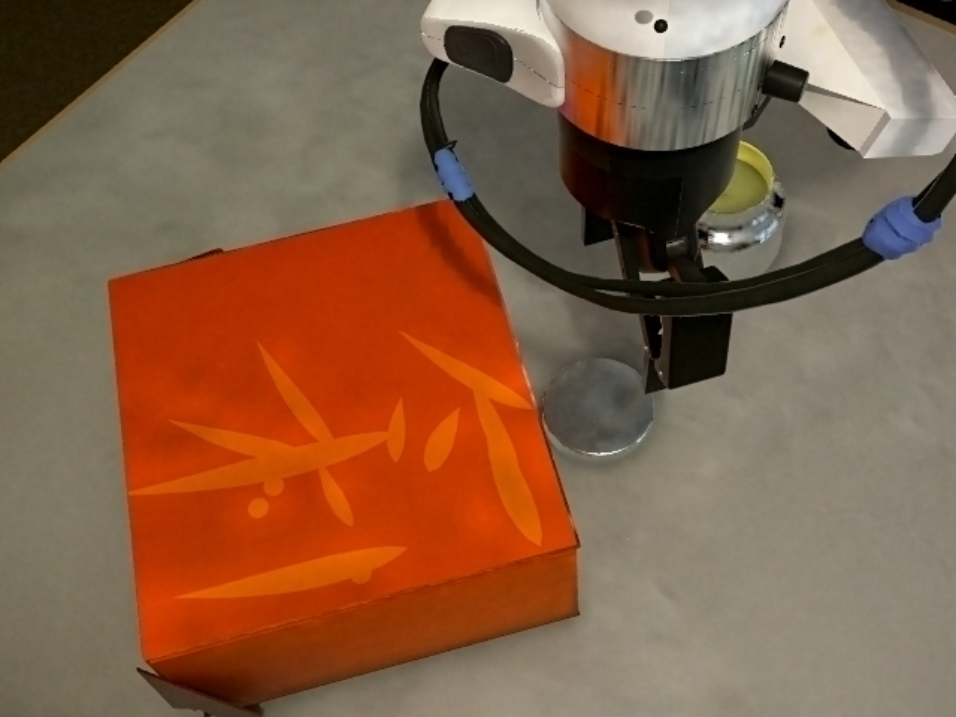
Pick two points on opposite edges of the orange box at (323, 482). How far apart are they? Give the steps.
Physical size ≈ 23.1 cm
Edge pixels: (256, 243), (376, 670)
Size in the image = √((376 - 256)² + (670 - 243)²) = 444 px
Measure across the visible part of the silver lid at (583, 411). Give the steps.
Physical size ≈ 6.3 cm
Edge pixels: (542, 411), (653, 411)
Size in the image = 653 - 542 = 111 px
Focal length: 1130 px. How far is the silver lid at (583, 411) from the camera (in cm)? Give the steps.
Depth = focal length · physical size / size in the image = 1130 · 6.3 / 111 = 64.1 cm
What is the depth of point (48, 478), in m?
0.660
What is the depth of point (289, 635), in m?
0.508
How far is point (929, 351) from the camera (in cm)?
66.1
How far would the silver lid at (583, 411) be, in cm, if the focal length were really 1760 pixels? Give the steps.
Depth = focal length · physical size / size in the image = 1760 · 6.3 / 111 = 99.9 cm
